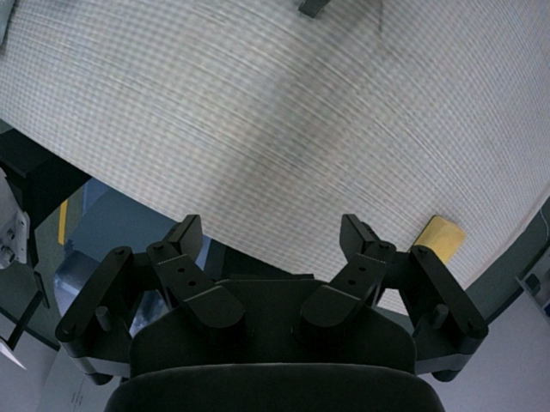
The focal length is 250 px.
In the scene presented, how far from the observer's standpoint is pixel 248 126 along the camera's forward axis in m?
0.240

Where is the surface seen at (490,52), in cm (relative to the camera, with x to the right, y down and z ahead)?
(27.4, -19.5, 18.6)

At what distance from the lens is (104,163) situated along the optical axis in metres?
0.248

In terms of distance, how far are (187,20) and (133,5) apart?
0.066 m

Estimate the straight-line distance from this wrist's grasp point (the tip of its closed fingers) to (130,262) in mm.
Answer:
86

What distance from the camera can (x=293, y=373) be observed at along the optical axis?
0.025 metres

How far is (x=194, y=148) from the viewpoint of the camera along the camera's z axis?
24.9 centimetres

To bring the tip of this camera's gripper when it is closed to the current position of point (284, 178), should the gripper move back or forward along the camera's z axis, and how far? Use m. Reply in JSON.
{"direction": "forward", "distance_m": 0.118}

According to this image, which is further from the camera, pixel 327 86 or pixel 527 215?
pixel 527 215

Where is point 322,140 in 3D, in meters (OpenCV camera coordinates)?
(0.050, -0.069, 0.250)

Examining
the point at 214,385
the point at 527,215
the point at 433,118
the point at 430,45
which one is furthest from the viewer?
the point at 527,215

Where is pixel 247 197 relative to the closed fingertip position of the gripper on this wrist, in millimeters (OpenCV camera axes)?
(-29, -21, 128)

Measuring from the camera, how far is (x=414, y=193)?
28.8 cm

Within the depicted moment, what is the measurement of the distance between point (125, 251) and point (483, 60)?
398 millimetres

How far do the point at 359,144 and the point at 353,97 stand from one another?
0.173ft

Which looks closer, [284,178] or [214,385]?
[214,385]

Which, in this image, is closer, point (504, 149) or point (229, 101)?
point (229, 101)

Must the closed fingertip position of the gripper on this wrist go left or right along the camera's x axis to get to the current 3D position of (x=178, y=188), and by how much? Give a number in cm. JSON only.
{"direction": "left", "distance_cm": 10.9}

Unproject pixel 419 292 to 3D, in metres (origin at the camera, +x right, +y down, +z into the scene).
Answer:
(0.068, 0.041, 0.099)

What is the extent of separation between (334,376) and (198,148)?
0.834 ft

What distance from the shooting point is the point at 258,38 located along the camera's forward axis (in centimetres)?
19.5

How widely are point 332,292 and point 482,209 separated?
40.8 centimetres

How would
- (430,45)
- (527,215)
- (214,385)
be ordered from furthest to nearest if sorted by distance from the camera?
(527,215) → (430,45) → (214,385)

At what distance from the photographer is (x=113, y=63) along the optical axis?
0.627ft

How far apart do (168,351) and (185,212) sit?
251 mm

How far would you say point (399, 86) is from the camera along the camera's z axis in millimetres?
220

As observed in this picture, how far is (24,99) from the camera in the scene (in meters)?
0.187
